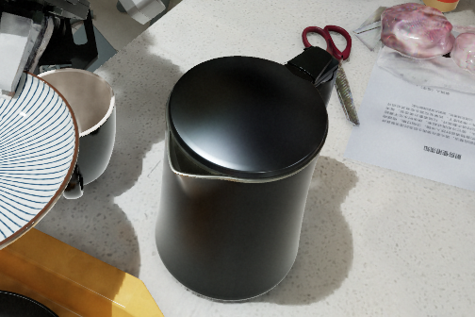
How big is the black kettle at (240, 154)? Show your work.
Physical span ≈ 21.4 cm
Edge pixels: (218, 299), (256, 57)
Span in pixels = sqrt((256 - 218)^2 + (299 - 57)^2) = 245 px
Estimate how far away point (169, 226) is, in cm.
46.8
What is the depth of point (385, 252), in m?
0.54
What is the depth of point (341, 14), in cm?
80.7
